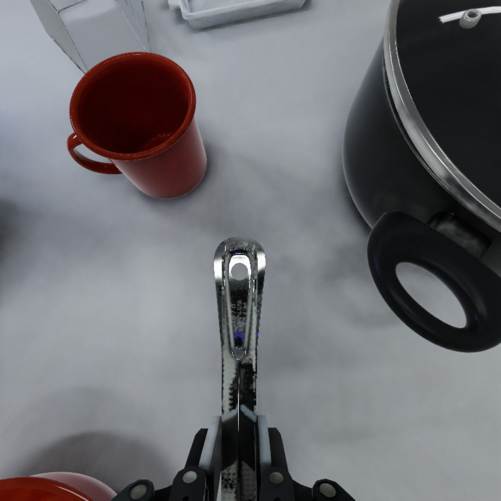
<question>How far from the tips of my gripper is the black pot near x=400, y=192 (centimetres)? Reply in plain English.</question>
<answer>Straight-line range from the fingertips to the black pot near x=400, y=192: 17.8 centimetres.</answer>
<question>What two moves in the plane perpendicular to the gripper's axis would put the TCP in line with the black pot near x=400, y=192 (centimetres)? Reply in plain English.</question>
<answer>To line the gripper up with the black pot near x=400, y=192 in its own frame, it should move 10.6 centimetres right and 14.2 centimetres up.</answer>
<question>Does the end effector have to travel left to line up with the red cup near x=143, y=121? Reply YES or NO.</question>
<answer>YES.</answer>
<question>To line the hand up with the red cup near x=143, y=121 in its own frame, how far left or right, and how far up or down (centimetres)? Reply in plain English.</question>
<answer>In the gripper's own frame, pointing the fingers straight at the red cup near x=143, y=121 calls for a shift of 9.9 centimetres left and 23.4 centimetres up.</answer>
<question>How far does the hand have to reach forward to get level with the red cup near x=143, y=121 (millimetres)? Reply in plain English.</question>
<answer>Projected onto the approach axis, the distance from the fingertips to the red cup near x=143, y=121 comes to 89 millimetres.</answer>
